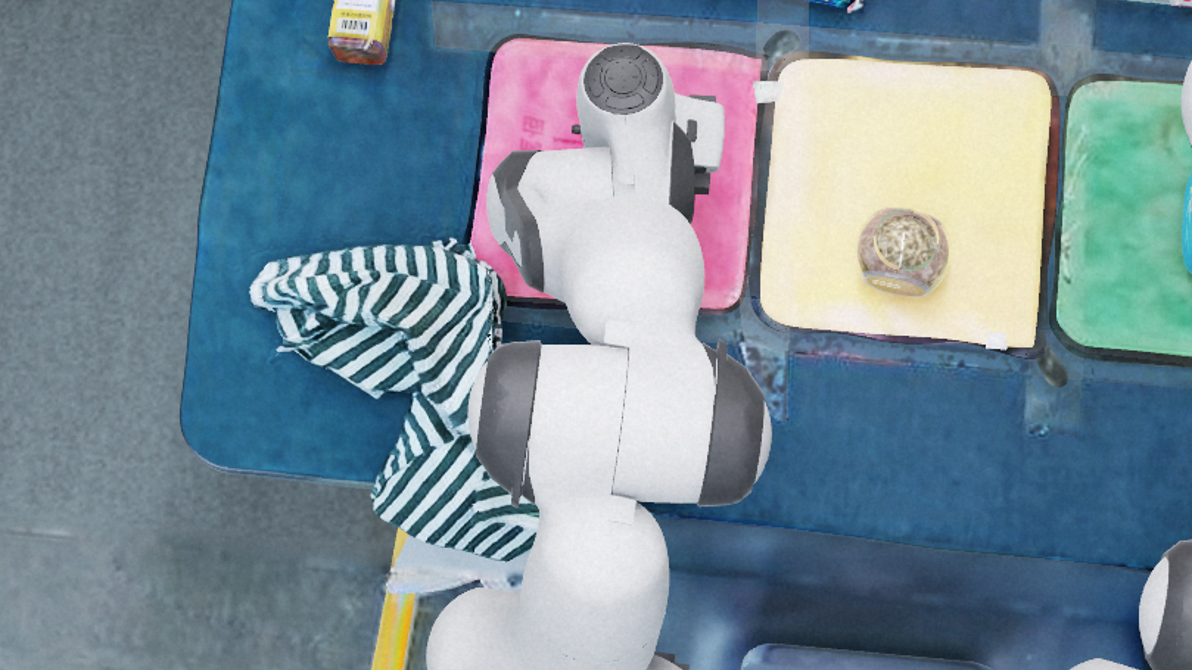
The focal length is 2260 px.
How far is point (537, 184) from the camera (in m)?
1.962
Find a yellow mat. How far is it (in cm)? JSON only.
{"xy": [1012, 147], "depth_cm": 228.6}
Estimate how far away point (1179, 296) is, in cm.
222.3
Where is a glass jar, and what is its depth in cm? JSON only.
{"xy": [914, 252], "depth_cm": 218.6}
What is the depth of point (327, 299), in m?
2.311
